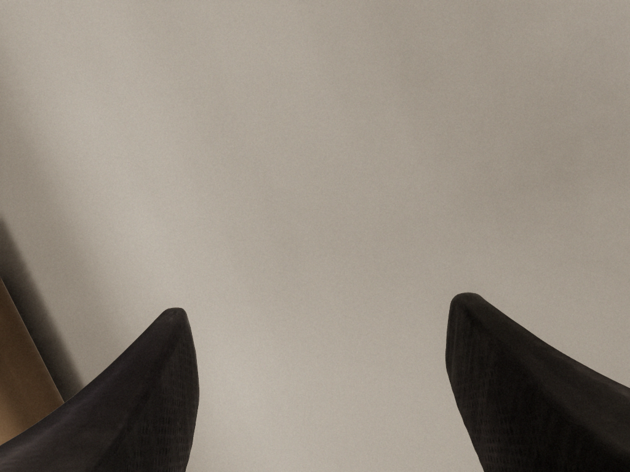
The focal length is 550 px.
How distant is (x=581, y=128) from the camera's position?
0.20m

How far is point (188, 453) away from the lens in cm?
11.1

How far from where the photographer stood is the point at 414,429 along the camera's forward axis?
226mm

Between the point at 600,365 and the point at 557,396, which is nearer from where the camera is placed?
the point at 557,396

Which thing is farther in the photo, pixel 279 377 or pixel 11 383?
pixel 279 377

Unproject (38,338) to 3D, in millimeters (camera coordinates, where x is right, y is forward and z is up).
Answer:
(-99, 195, -37)

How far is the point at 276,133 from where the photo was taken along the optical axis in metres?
0.18

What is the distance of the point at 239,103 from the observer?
179 millimetres

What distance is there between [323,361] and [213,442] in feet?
0.18

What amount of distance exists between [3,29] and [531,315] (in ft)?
0.69

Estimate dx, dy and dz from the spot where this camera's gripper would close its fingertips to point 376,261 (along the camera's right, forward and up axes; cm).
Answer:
(2.1, 7.7, 1.4)

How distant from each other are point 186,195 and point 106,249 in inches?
1.32

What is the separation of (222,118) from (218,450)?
130mm

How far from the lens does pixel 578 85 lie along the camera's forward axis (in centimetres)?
19.1

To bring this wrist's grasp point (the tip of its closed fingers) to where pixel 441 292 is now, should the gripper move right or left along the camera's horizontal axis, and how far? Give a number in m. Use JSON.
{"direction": "right", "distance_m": 0.047}

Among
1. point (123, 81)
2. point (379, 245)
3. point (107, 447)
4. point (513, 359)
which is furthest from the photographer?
point (379, 245)

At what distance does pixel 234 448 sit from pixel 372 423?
0.186ft

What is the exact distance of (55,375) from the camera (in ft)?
0.66

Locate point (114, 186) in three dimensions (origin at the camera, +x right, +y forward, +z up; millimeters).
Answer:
(-67, 182, 16)

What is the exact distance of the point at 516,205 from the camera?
0.661 ft

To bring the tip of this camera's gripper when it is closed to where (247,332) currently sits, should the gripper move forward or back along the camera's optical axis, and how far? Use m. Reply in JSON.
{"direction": "forward", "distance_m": 0.080}

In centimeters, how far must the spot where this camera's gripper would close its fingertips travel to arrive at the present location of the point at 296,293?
7.8

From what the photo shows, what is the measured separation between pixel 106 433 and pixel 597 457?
0.06 meters

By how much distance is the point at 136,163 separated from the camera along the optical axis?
180mm

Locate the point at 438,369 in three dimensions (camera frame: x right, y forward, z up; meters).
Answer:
(0.050, 0.219, -0.054)

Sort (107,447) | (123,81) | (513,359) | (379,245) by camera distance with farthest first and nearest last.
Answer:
(379,245) > (123,81) > (513,359) > (107,447)

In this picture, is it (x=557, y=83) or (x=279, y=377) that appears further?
(x=279, y=377)
